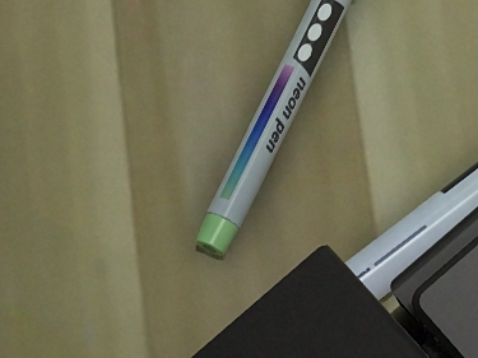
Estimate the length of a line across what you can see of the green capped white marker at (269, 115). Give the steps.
Actual size ~ 1.2 cm
Edges: (257, 109), (290, 125)
Size in the image = sqrt((290 - 257)**2 + (125 - 109)**2) = 37 px
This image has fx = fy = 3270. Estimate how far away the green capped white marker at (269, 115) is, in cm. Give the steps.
Distance = focal length * actual size / size in the image = 3270 * 1.2 / 37 = 106.1 cm
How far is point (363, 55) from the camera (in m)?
1.078
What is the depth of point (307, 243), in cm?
105.5
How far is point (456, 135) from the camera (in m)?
1.069
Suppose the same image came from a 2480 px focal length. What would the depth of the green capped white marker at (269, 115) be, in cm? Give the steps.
Distance = focal length * actual size / size in the image = 2480 * 1.2 / 37 = 80.4 cm
